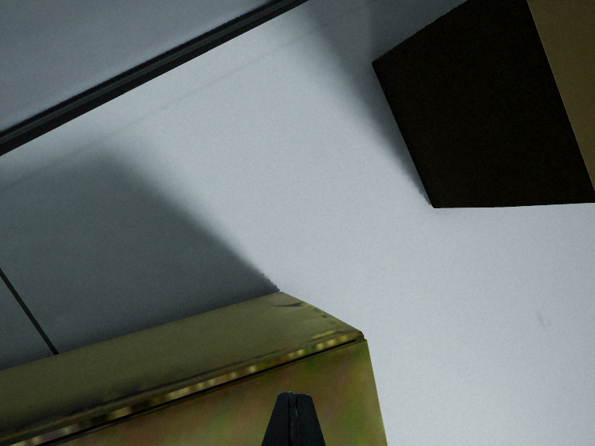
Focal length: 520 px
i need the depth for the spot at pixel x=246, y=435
About 0.190 metres
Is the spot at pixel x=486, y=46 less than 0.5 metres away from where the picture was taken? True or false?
True
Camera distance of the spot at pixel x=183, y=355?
About 0.222 metres
